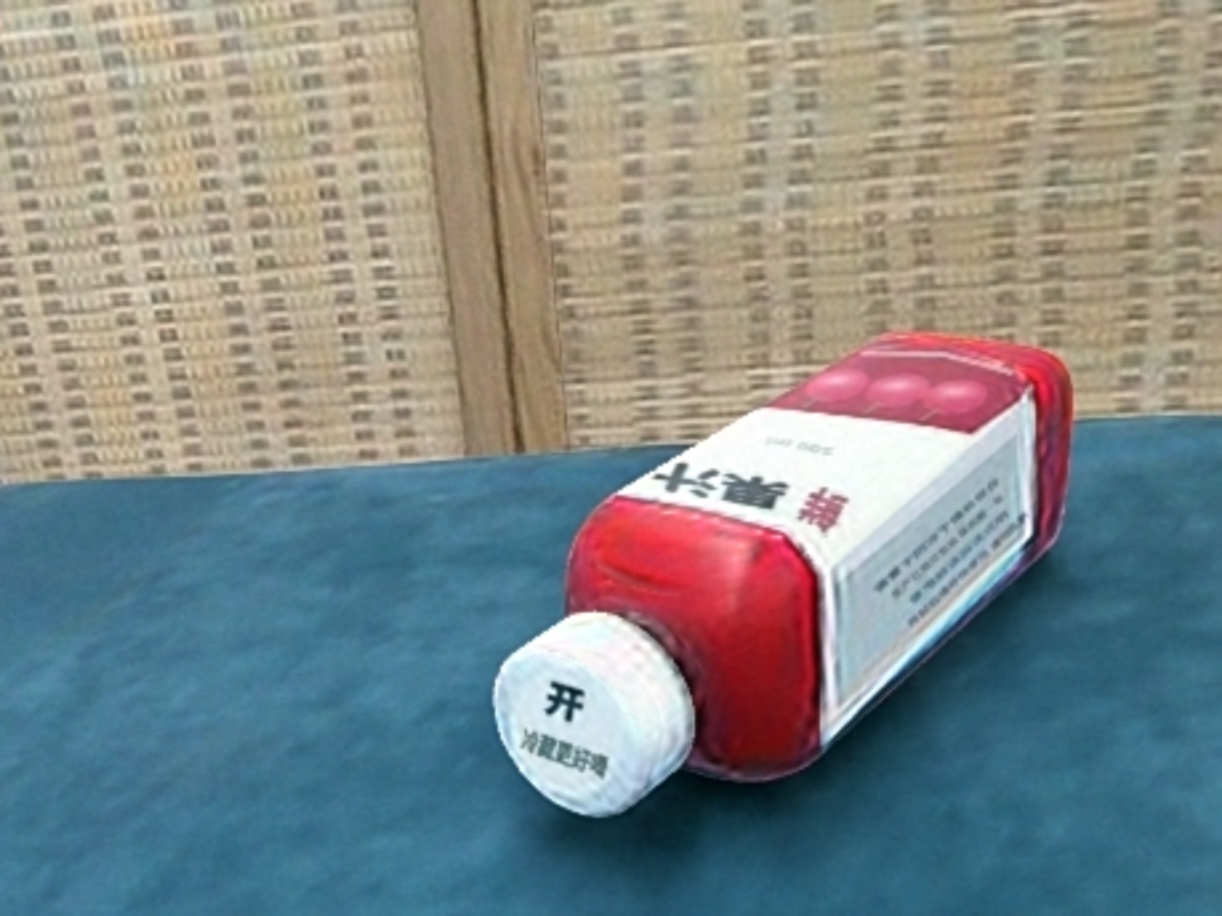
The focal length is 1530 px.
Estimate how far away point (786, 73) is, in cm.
77.7
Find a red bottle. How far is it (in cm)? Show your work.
Pixel: (914, 499)
Edge pixels: (754, 410), (934, 649)
Span in the image = √((934 − 754)² + (649 − 410)²) = 299 px
True span ≈ 7.3 cm
Depth = focal length × true span ÷ span in the image = 1530 × 7.3 ÷ 299 = 37.4 cm
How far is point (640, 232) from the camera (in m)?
0.83
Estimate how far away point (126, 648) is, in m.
0.45
